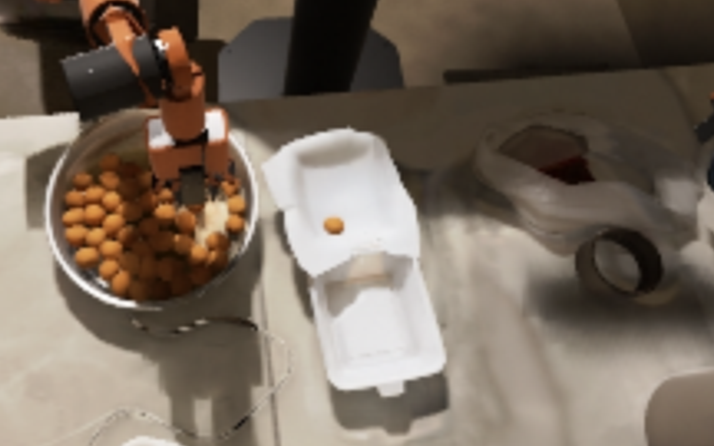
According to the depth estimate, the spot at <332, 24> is 1.237 m from the camera.
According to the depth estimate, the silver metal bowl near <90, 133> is 0.845 m from the camera.
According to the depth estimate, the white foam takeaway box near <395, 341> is 0.884 m from the camera.
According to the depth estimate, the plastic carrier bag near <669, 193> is 0.952 m from the camera.
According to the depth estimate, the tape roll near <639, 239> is 0.942 m from the camera.
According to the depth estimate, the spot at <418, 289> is 0.868 m from the camera.
